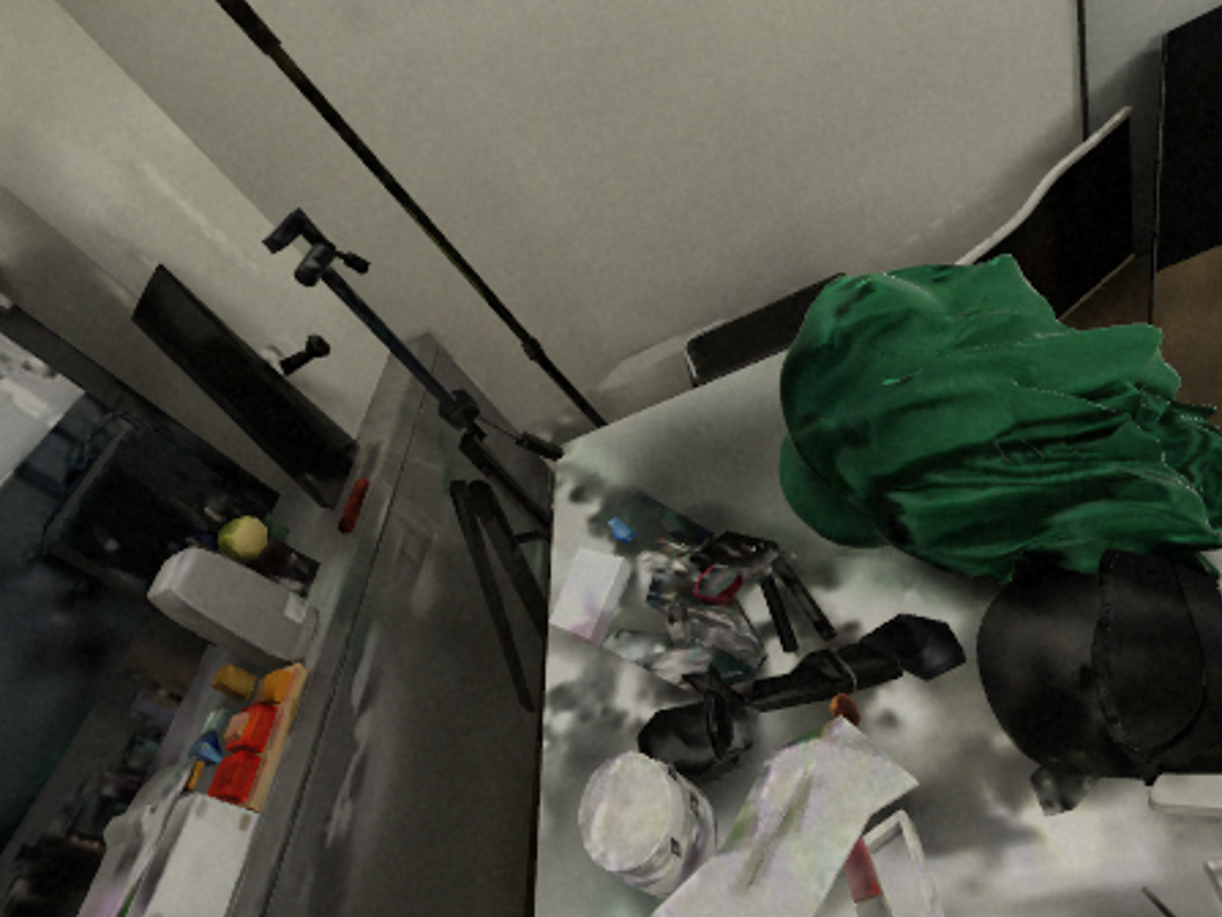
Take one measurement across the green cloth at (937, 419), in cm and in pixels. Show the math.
True size ≈ 44.8 cm
Endpoints: (785, 421), (1211, 416)
Size in the image = √((1211 − 785)² + (421 − 416)²) = 426 px
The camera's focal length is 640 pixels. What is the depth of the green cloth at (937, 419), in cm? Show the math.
Depth = focal length × true size / size in the image = 640 × 44.8 / 426 = 67.3 cm
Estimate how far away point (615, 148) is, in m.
1.458
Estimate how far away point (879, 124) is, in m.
1.448
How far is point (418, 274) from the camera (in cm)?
164.3
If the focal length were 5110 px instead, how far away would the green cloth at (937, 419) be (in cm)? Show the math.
Depth = focal length × true size / size in the image = 5110 × 44.8 / 426 = 537.4 cm
